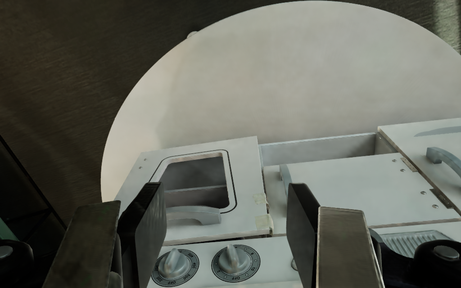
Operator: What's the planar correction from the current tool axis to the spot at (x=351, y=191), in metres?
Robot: right: 0.183m / down: 0.139m
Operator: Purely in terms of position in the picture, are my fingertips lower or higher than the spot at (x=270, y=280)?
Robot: higher
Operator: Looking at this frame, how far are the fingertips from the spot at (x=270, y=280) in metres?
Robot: 0.275m
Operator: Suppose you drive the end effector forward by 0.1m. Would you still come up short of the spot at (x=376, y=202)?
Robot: yes
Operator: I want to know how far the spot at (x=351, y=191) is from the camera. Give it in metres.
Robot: 0.492m
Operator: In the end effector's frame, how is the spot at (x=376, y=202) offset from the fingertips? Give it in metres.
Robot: right: 0.207m / down: 0.142m / forward: 0.310m
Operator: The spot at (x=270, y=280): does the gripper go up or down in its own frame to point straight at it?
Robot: down
